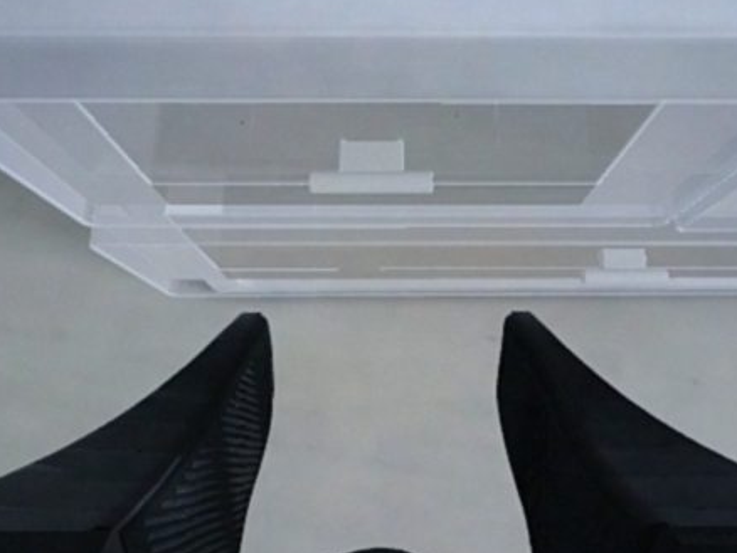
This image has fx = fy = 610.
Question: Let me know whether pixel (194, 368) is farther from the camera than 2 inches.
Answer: yes

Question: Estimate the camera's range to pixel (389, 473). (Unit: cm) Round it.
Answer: around 30 centimetres

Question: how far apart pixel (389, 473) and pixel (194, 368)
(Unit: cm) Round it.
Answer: around 22 centimetres

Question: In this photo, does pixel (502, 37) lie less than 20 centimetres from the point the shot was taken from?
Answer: yes

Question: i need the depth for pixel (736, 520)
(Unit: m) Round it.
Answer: around 0.06 metres

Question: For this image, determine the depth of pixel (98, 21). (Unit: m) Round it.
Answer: around 0.09 metres

